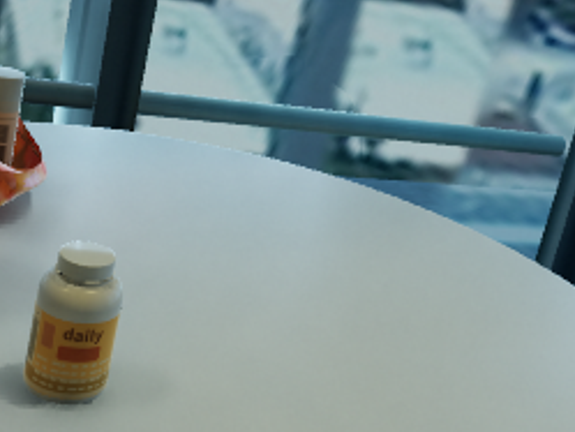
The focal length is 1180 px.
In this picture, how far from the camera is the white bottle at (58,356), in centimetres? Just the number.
78.6
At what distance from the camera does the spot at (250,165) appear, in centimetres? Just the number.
130.1
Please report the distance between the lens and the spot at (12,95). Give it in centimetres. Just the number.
103.6
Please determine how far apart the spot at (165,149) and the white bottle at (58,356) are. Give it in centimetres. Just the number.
53.0
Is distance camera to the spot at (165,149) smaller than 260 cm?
yes
